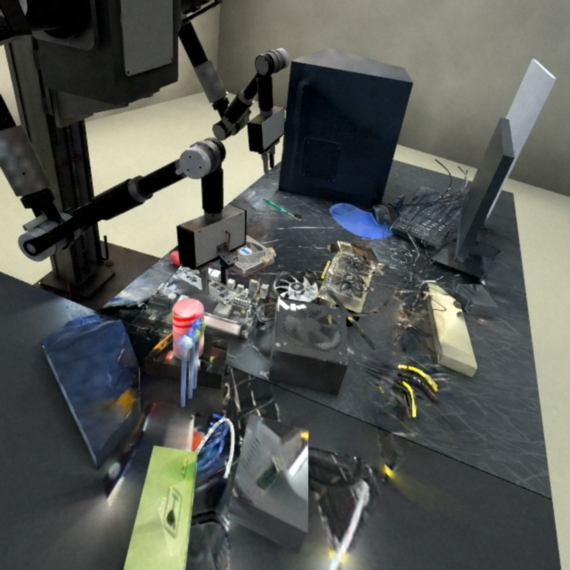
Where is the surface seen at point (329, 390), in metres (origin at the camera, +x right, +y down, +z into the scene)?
(0.086, 0.206, 0.846)

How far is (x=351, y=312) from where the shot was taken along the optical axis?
981mm

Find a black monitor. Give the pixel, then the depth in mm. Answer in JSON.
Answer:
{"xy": [475, 254], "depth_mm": 1363}

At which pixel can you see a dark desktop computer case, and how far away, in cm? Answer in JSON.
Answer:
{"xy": [333, 108], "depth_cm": 136.0}

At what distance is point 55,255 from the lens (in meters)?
1.447

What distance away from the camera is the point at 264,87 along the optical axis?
1.180 meters

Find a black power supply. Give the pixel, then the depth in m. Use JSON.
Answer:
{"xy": [323, 350], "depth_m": 0.821}

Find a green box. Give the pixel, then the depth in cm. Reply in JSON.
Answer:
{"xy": [174, 467], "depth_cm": 62.5}

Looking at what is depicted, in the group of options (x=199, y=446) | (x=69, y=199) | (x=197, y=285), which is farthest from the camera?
(x=69, y=199)

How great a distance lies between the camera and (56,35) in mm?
857

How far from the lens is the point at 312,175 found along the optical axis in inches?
59.08

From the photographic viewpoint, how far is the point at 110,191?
2.747ft

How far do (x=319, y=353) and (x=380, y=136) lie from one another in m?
0.884

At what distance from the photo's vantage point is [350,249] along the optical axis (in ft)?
3.790

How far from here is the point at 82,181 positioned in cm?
135.9

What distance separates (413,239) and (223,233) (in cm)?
73.9

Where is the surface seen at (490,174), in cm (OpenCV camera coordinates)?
(51.5, -27.8, 108.7)

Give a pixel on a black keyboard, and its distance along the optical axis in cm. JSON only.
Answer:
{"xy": [437, 223], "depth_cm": 147.7}

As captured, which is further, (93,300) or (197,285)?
(93,300)

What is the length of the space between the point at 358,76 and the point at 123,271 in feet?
3.458

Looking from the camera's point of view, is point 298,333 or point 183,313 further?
point 298,333

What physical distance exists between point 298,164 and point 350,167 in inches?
6.94
